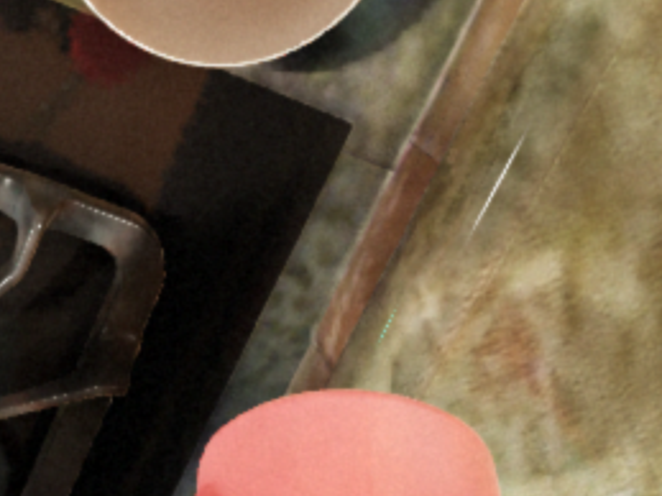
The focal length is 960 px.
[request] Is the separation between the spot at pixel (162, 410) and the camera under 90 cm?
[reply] Yes.
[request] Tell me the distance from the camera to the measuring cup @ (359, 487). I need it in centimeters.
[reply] 14.6 cm.
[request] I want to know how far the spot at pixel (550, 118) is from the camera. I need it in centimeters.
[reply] 25.7 cm.
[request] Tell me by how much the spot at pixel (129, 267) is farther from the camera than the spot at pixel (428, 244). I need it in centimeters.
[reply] 11.7 cm.
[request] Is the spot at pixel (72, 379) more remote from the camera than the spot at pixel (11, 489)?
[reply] No.
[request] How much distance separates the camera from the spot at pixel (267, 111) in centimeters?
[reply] 40.9 cm.
